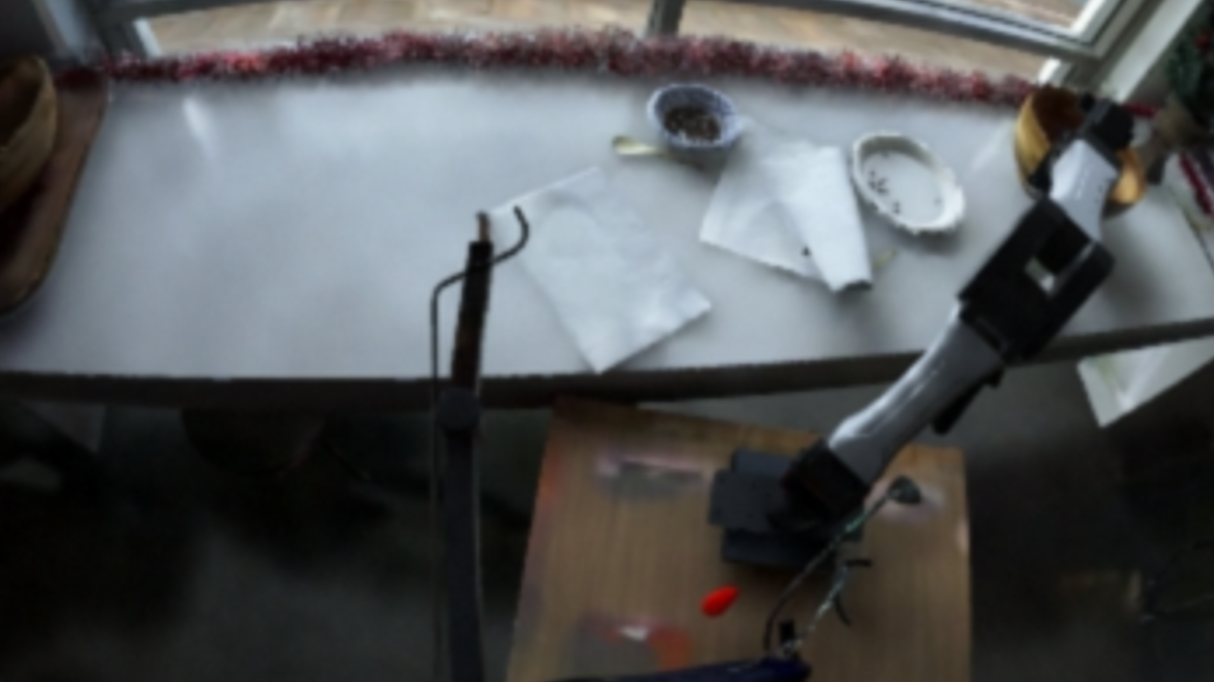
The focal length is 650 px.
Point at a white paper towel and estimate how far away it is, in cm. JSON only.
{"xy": [627, 302], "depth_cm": 83.0}
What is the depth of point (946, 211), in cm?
101.9
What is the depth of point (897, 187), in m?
1.03
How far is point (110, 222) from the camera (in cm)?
75.4
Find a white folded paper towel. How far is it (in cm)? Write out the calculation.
Pixel: (788, 187)
Endpoints: (720, 176), (863, 228)
Apparent size = sqrt((863 - 720)^2 + (228 - 176)^2) = 152 px
Actual size: about 22.9 cm
Depth = focal length * actual size / apparent size = 650 * 22.9 / 152 = 97.9 cm
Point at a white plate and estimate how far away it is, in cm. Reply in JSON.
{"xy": [914, 190], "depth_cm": 103.6}
